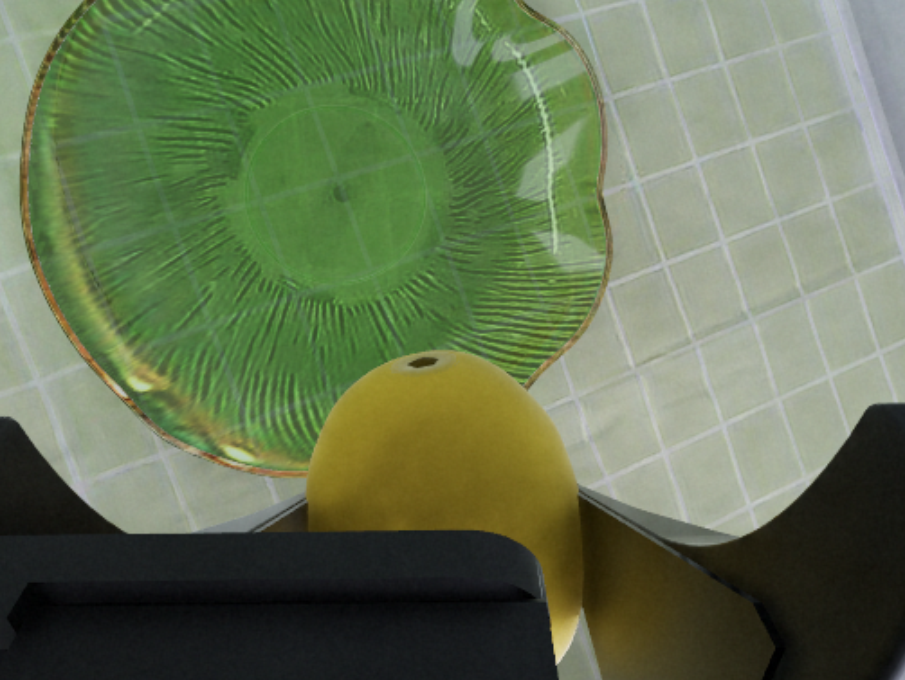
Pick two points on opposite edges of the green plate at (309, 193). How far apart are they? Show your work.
True span ≈ 23.5 cm
Opposite edges: (36, 274), (587, 59)
Span in pixels = √((587 - 36)² + (274 - 59)²) = 591 px
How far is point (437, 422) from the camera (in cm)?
11.8
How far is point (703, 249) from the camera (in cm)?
32.0
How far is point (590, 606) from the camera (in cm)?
12.7
